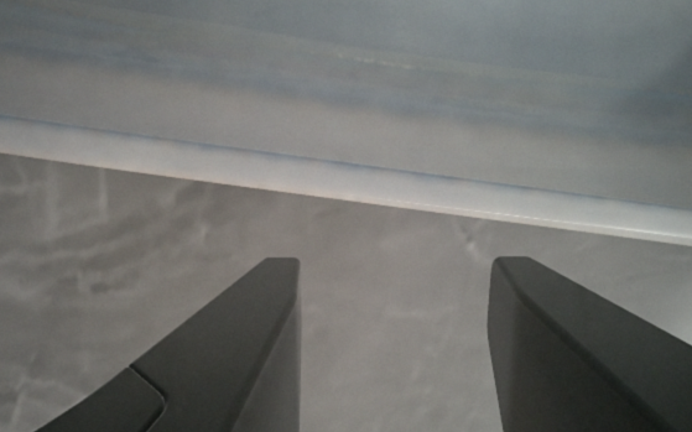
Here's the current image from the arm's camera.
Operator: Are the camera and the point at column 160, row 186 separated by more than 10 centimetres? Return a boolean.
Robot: True
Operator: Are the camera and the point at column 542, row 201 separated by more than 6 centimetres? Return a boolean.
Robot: True
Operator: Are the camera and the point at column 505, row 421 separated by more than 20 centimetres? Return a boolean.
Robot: False
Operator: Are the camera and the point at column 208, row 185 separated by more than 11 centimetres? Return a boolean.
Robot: True
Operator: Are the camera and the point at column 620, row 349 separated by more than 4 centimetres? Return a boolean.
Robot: True
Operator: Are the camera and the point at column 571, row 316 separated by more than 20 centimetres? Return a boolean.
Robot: False
